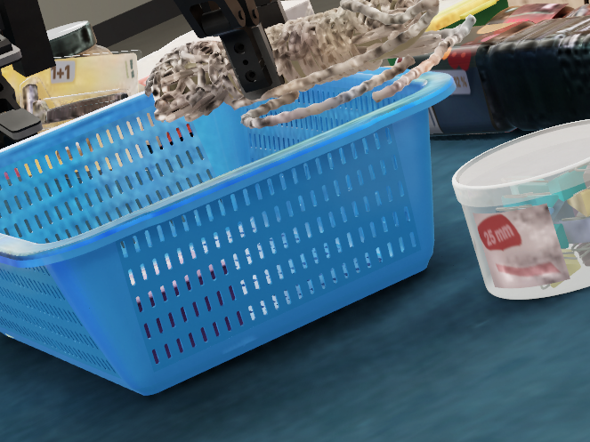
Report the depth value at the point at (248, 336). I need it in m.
1.38 m.
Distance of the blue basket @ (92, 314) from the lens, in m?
1.34 m.
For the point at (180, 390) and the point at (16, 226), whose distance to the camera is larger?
The point at (16, 226).
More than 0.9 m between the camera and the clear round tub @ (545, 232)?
Yes.
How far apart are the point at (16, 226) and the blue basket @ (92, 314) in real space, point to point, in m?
0.59 m.
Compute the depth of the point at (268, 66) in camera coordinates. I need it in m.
1.29 m.
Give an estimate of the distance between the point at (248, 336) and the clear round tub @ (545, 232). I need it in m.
0.19 m.
